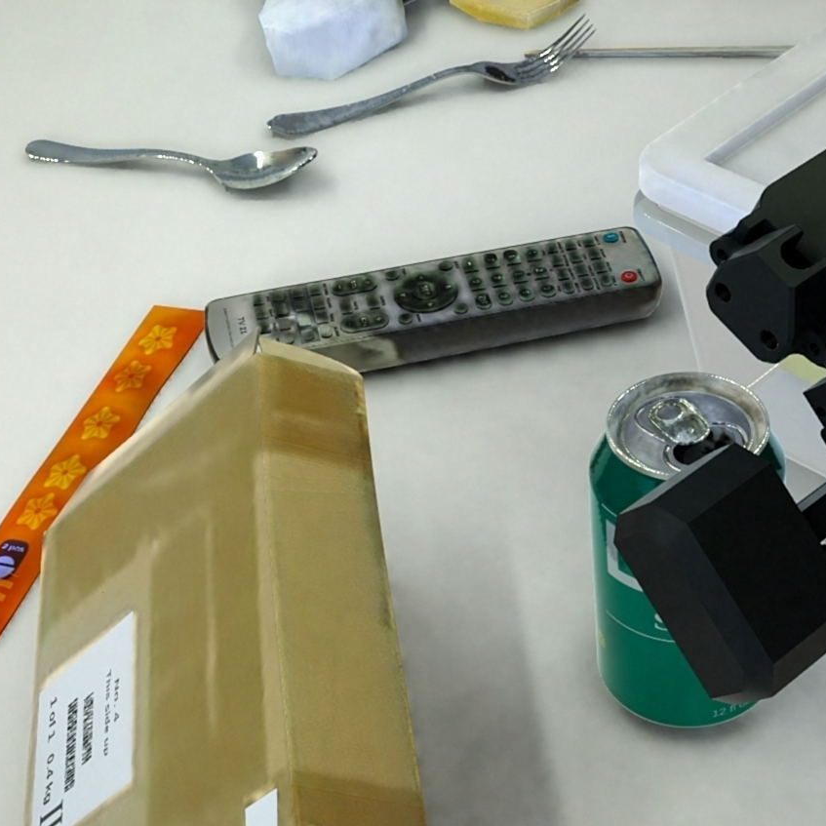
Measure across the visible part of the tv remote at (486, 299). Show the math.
Physical size ~ 20.5 cm
Endpoints: (207, 349), (659, 269)
Size in the image = sqrt((659 - 207)**2 + (349 - 269)**2) = 459 px
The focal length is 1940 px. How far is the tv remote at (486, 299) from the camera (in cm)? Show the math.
Distance = focal length * physical size / size in the image = 1940 * 20.5 / 459 = 86.6 cm
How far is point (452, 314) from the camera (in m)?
0.860
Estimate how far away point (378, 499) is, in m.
0.807
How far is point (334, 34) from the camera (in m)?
1.061
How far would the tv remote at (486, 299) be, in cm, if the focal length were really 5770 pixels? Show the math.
Distance = focal length * physical size / size in the image = 5770 * 20.5 / 459 = 257.7 cm
